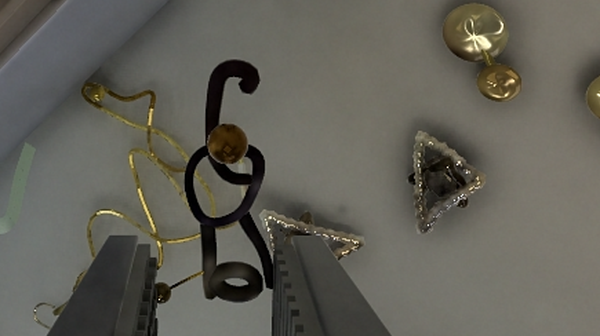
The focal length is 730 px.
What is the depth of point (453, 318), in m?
0.195
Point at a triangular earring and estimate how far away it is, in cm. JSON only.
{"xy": [443, 182], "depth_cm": 17.9}
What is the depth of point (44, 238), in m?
0.229
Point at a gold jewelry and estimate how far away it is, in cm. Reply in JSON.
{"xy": [100, 90], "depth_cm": 20.7}
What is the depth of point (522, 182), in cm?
18.4
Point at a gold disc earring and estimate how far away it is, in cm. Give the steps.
Pixel: (465, 32)
Endpoints: (456, 8), (519, 92)
Span in the image = √((519 − 456)² + (92 − 8)²) = 105 px
Real span ≈ 2.6 cm
Depth = focal length × real span ÷ span in the image = 730 × 2.6 ÷ 105 = 18.1 cm
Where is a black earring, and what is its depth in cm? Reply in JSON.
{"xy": [235, 148], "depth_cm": 10.3}
